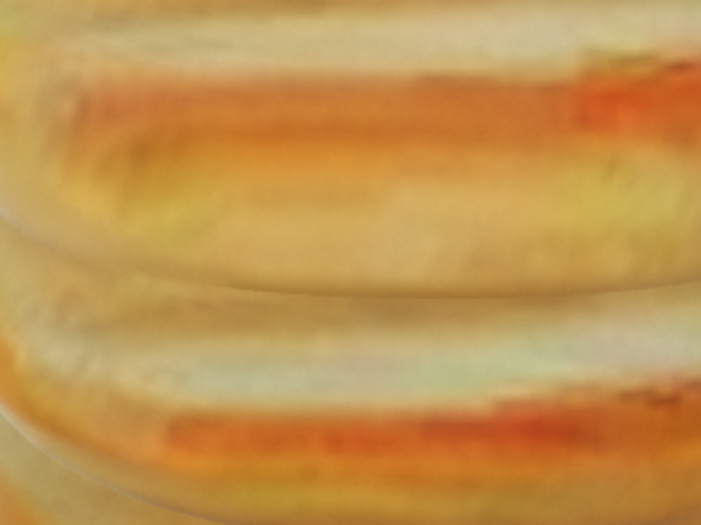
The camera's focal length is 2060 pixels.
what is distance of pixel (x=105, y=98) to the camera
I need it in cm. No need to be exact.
about 11 cm
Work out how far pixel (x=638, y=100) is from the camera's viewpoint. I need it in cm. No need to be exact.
about 11 cm
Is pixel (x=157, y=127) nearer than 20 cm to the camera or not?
yes
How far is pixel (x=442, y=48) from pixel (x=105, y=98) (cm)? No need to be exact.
about 2 cm
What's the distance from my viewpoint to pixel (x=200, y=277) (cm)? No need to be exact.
about 12 cm
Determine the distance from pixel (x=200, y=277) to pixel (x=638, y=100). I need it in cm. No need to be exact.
about 3 cm
